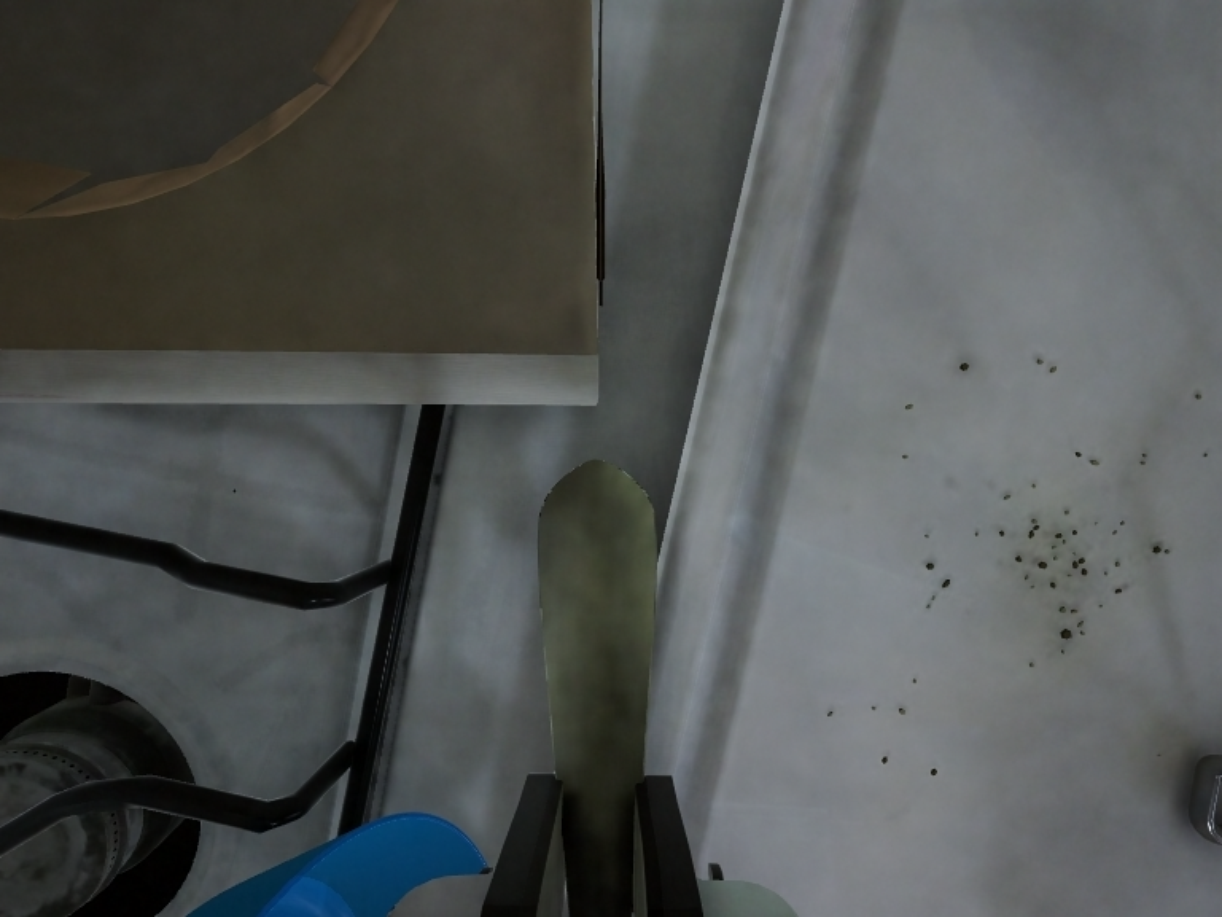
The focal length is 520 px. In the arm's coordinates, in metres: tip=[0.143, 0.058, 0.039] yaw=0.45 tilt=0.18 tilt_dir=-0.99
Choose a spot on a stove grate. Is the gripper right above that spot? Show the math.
Stove grate: pixel (225, 815)
Where the gripper would land: (599, 672)
Gap right in the picture ≈ -0.092 m
Gap up in the picture ≈ -0.021 m
Picture right, in the arm's axes = (cos(yaw), sin(yaw)) = (cos(0.45), sin(0.45)) = (0.900, 0.435)
Picture up, in the arm's axes = (-sin(yaw), cos(yaw)) = (-0.435, 0.900)
Move = gap right × picture right + gap up × picture up = -0.092 × (0.900, 0.435) + (-0.021) × (-0.435, 0.900) = (-0.074, -0.059) m
New position = tip + move = (0.143, 0.058) + (-0.074, -0.059) = (0.069, -0.001) m
Distance to move = √((-0.074)² + (-0.059)²) = 0.095 m
Lined up (within 0.02 m)? 0.095 ≥ 0.02, so no
